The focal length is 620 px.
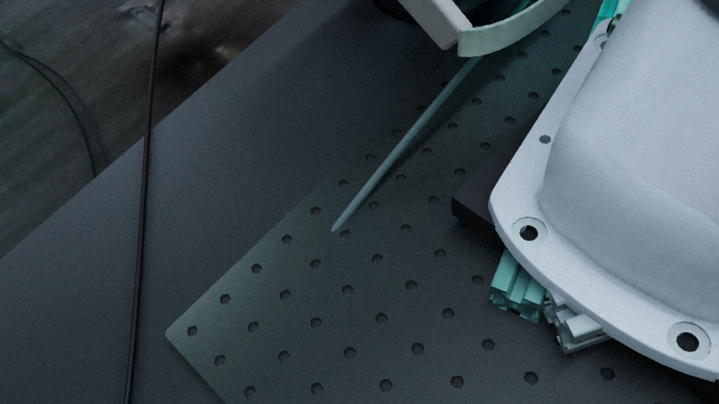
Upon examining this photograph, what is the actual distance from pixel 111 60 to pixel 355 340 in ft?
4.94

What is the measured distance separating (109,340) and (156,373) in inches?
1.55

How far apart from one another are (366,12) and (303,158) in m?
0.14

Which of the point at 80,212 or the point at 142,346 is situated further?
the point at 80,212

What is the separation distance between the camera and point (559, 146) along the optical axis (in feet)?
0.93

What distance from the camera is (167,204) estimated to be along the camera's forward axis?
0.41 metres

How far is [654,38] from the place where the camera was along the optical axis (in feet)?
0.85

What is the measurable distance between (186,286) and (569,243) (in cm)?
22.2

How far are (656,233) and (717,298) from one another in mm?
36

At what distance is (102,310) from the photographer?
0.38 meters

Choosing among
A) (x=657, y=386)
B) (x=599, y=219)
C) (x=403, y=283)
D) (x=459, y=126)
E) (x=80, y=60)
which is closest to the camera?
(x=599, y=219)

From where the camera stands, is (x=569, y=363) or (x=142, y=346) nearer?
(x=569, y=363)

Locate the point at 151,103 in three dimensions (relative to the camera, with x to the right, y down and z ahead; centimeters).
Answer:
(-15.7, -7.4, 45.9)

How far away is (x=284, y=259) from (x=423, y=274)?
8.1 centimetres

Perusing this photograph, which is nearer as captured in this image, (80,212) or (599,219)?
(599,219)

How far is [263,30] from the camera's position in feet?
5.24

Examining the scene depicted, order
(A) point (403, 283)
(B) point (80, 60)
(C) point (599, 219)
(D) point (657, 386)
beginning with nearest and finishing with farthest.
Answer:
(C) point (599, 219), (D) point (657, 386), (A) point (403, 283), (B) point (80, 60)

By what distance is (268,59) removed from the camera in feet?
1.56

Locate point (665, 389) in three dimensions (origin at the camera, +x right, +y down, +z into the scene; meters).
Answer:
(0.144, 0.089, 0.312)

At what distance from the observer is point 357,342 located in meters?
0.34

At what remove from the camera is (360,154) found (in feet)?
1.32

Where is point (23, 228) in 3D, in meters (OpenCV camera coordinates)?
(-0.757, 0.060, 1.359)

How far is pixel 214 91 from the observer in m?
0.46
